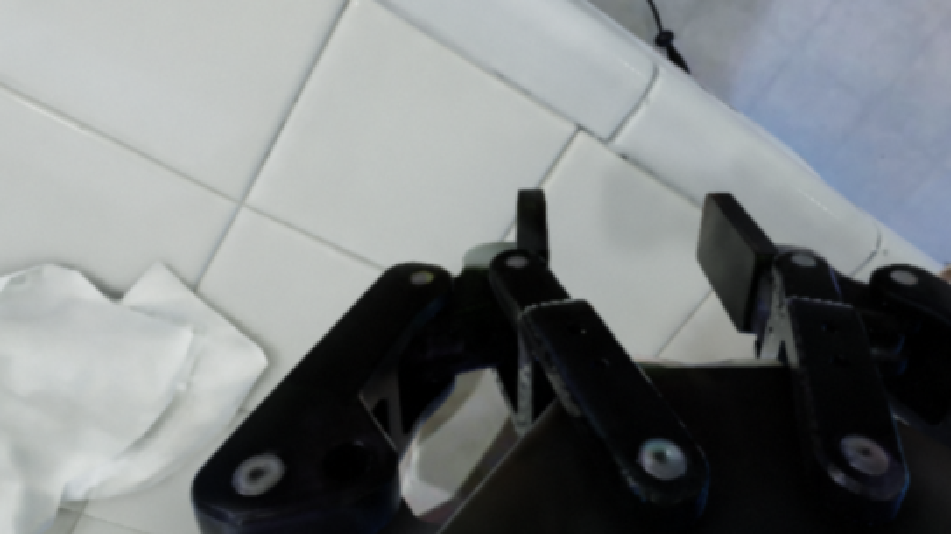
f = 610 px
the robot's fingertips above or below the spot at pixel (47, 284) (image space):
above
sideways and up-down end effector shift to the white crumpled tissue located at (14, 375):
left: 269 mm / down: 117 mm
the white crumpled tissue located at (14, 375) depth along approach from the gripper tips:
91 mm
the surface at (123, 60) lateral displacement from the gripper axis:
left: 186 mm
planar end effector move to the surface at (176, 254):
left: 189 mm / down: 63 mm
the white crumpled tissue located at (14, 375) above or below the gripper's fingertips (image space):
below
